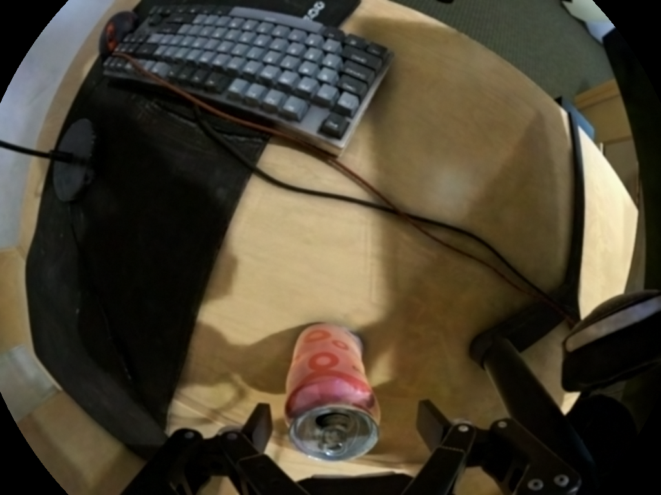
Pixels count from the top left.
> Straight-line distance, the pink soda can near (341, 415) to the reddish-brown mouse cable near (390, 202) (centimetres)? Reply in plain English.
From the pink soda can near (341, 415) to the reddish-brown mouse cable near (390, 202) it is 17.4 centimetres.
> the depth at the reddish-brown mouse cable near (390, 202) (centimetres)? Reply in plain English.
From where the picture was taken, the reddish-brown mouse cable near (390, 202) is about 21.6 centimetres away.
> Based on this photo, what's the distance between the black keyboard cable near (314, 193) and the spot at (516, 138) (centimetres)? Reply in plain English.
The direct distance between the black keyboard cable near (314, 193) and the spot at (516, 138) works out to 25.1 centimetres.
> From the viewpoint of this shot, is the black keyboard cable near (314, 193) under 34 centimetres away? Write 1 for yes and 0 for no.
1
